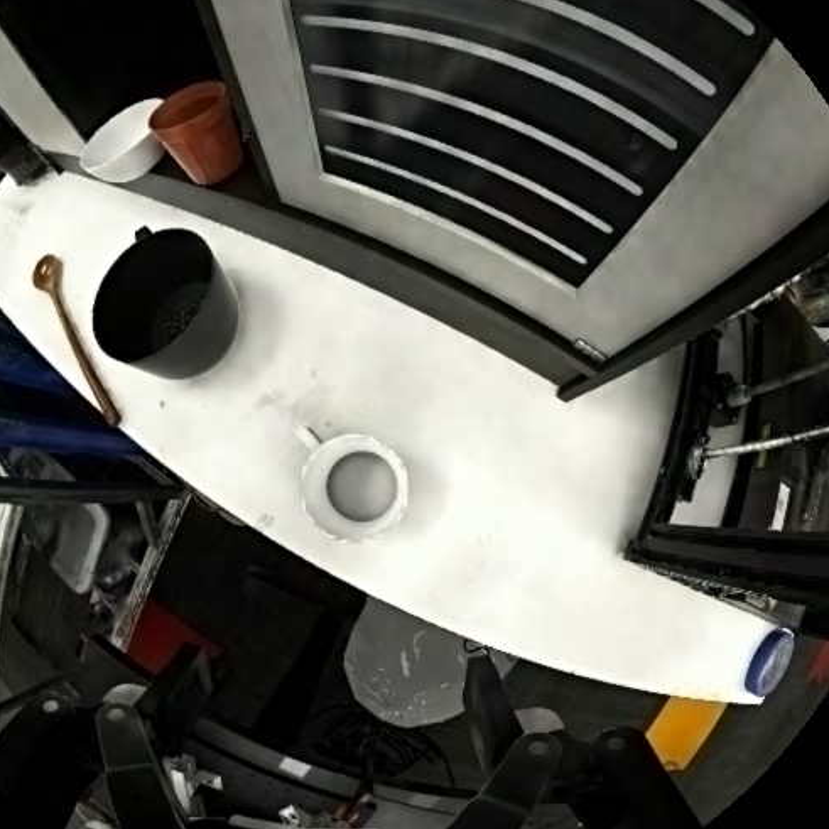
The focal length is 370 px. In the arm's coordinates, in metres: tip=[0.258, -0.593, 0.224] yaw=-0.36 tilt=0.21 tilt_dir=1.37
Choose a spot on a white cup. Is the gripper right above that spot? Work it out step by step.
White cup: at (355, 505)
Where the gripper would land: (365, 556)
Offset right in the image ~ -0.008 m
Offset up in the image ~ 0.044 m
Image right, in the arm's axes = (cos(yaw), sin(yaw)) = (cos(-0.36), sin(-0.36)) = (0.936, -0.352)
Image up, in the arm's axes = (-sin(yaw), cos(yaw)) = (0.352, 0.936)
Move = offset right * image right + offset up * image up = -0.008 * (0.936, -0.352) + 0.044 * (0.352, 0.936) = (0.008, 0.044) m
New position = tip + move = (0.258, -0.593) + (0.008, 0.044) = (0.266, -0.549) m
Length of the move = sqrt(0.008**2 + 0.044**2) = 0.045 m
Lined up (within 0.02 m)? 0.045 >= 0.02, so no
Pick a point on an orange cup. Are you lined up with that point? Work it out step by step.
Orange cup: at (206, 151)
Where the gripper would land: (365, 556)
Offset right in the image ~ -0.132 m
Offset up in the image ~ 0.328 m
Image right, in the arm's axes = (cos(yaw), sin(yaw)) = (cos(-0.36), sin(-0.36)) = (0.936, -0.352)
Image up, in the arm's axes = (-sin(yaw), cos(yaw)) = (0.352, 0.936)
Move = offset right * image right + offset up * image up = -0.132 * (0.936, -0.352) + 0.328 * (0.352, 0.936) = (-0.008, 0.353) m
New position = tip + move = (0.258, -0.593) + (-0.008, 0.353) = (0.250, -0.240) m
Length of the move = sqrt((-0.008)**2 + 0.353**2) = 0.353 m
Lined up (within 0.02 m)? 0.353 >= 0.02, so no
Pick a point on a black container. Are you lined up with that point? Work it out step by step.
Black container: at (134, 313)
Where the gripper would land: (365, 556)
Offset right in the image ~ -0.235 m
Offset up in the image ~ 0.220 m
Image right, in the arm's axes = (cos(yaw), sin(yaw)) = (cos(-0.36), sin(-0.36)) = (0.936, -0.352)
Image up, in the arm's axes = (-sin(yaw), cos(yaw)) = (0.352, 0.936)
Move = offset right * image right + offset up * image up = -0.235 * (0.936, -0.352) + 0.220 * (0.352, 0.936) = (-0.143, 0.289) m
New position = tip + move = (0.258, -0.593) + (-0.143, 0.289) = (0.115, -0.304) m
Length of the move = sqrt((-0.143)**2 + 0.289**2) = 0.322 m
Lined up (within 0.02 m)? 0.322 >= 0.02, so no
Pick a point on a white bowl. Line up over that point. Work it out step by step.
White bowl: at (120, 162)
Where the gripper would land: (365, 556)
Offset right in the image ~ -0.243 m
Offset up in the image ~ 0.355 m
Image right, in the arm's axes = (cos(yaw), sin(yaw)) = (cos(-0.36), sin(-0.36)) = (0.936, -0.352)
Image up, in the arm's axes = (-sin(yaw), cos(yaw)) = (0.352, 0.936)
Move = offset right * image right + offset up * image up = -0.243 * (0.936, -0.352) + 0.355 * (0.352, 0.936) = (-0.102, 0.418) m
New position = tip + move = (0.258, -0.593) + (-0.102, 0.418) = (0.156, -0.175) m
Length of the move = sqrt((-0.102)**2 + 0.418**2) = 0.430 m
Lined up before the move (within 0.02 m)? 0.430 >= 0.02, so no
